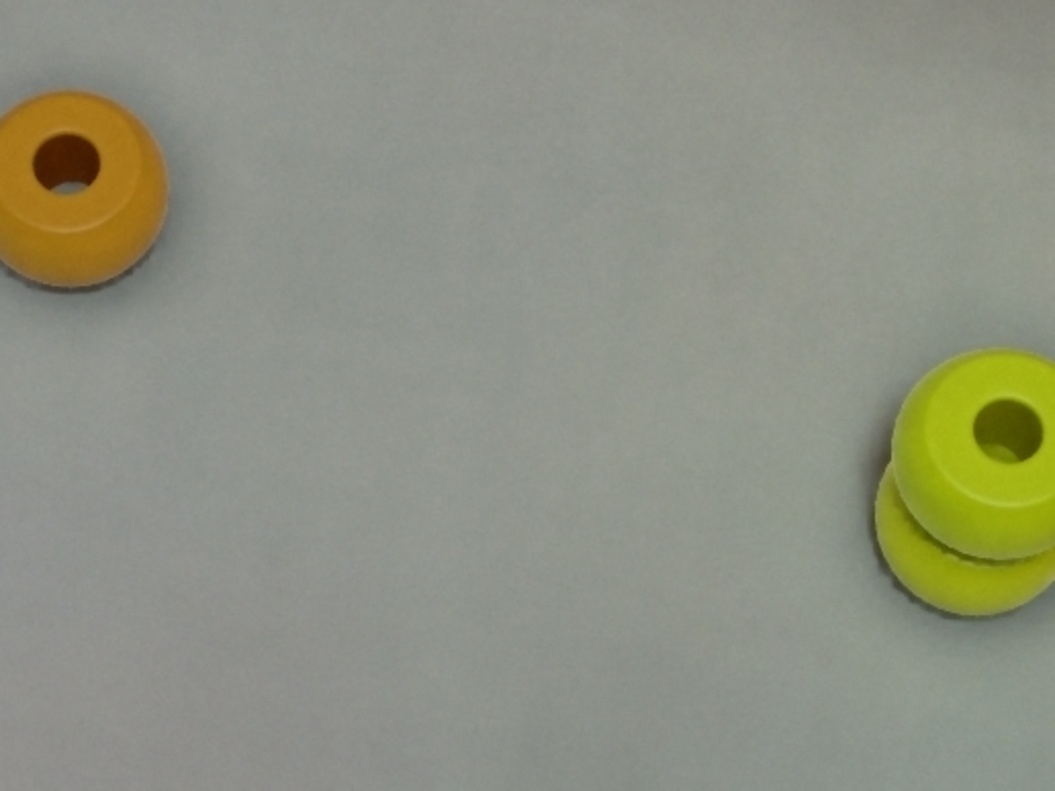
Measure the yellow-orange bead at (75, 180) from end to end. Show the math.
Real size ≈ 3.1 cm
Edges: (0, 257), (138, 118)
Apparent size = sqrt((138 - 0)^2 + (257 - 118)^2) = 196 px
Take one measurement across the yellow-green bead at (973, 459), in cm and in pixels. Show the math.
Real size ≈ 3.0 cm
Edges: (973, 352), (973, 555)
Apparent size = 555 - 352 = 203 px
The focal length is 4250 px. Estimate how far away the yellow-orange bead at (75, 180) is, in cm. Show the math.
Depth = focal length * real size / apparent size = 4250 * 3.1 / 196 = 67.2 cm
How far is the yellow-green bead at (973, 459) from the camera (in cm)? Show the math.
Depth = focal length * real size / apparent size = 4250 * 3.0 / 203 = 62.8 cm
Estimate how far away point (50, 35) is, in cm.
69.8
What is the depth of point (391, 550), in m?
0.662
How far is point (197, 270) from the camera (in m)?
0.681
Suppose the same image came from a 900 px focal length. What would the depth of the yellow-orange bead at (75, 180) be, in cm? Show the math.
Depth = focal length * real size / apparent size = 900 * 3.1 / 196 = 14.2 cm
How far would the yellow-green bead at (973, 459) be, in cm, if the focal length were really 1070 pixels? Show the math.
Depth = focal length * real size / apparent size = 1070 * 3.0 / 203 = 15.8 cm
